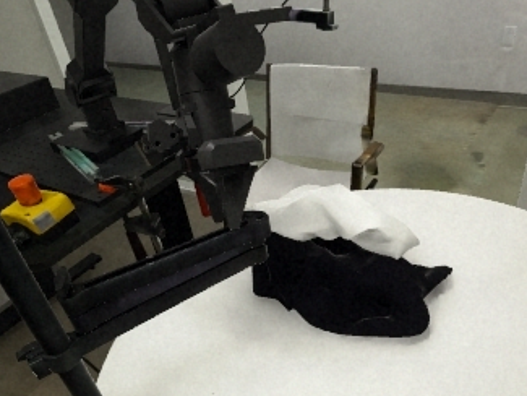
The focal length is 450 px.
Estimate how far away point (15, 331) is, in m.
1.766
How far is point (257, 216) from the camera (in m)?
0.556
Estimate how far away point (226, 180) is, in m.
0.500
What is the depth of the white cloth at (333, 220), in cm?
79.6
